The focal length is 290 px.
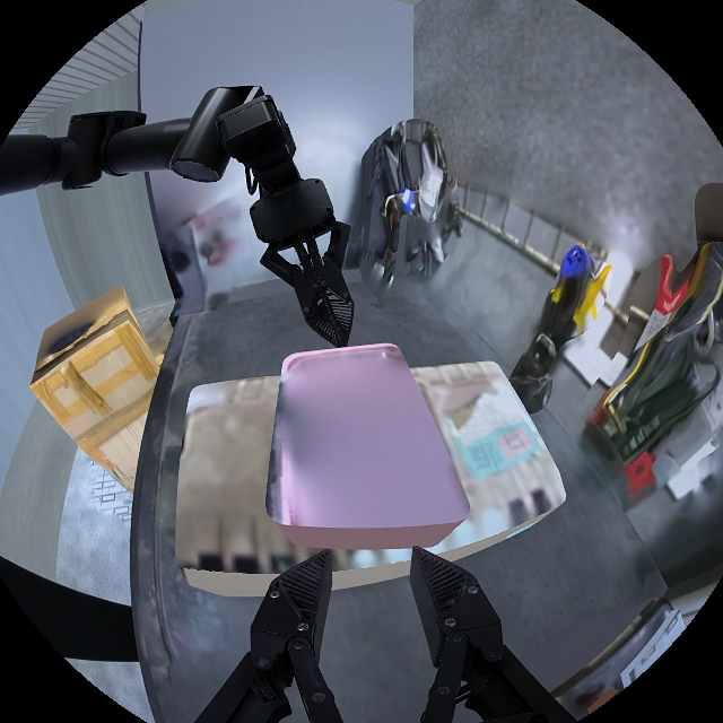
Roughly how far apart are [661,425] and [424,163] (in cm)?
52.2

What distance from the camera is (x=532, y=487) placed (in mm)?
220

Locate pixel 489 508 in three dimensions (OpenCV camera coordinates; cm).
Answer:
(11.0, 12.6, 20.9)

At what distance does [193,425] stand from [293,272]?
18.5cm

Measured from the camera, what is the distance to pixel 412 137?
379mm

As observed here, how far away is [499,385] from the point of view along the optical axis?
12.36 inches

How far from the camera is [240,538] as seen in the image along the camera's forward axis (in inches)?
7.05

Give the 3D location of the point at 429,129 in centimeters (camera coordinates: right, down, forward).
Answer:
(10.5, -35.8, 33.7)

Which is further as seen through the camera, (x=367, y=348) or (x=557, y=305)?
(x=557, y=305)

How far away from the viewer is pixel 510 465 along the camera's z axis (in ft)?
0.773

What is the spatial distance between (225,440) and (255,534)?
0.096 metres

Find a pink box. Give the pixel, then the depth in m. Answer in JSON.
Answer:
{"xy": [420, 539], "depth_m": 0.169}

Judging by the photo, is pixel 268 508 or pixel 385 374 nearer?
pixel 268 508

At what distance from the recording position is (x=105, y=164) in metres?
0.237

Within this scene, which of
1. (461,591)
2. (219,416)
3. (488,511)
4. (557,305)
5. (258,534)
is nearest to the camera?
(461,591)

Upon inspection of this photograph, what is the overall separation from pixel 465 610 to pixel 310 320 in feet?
0.855

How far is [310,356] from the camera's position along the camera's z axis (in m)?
0.253

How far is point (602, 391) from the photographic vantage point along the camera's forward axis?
0.274m
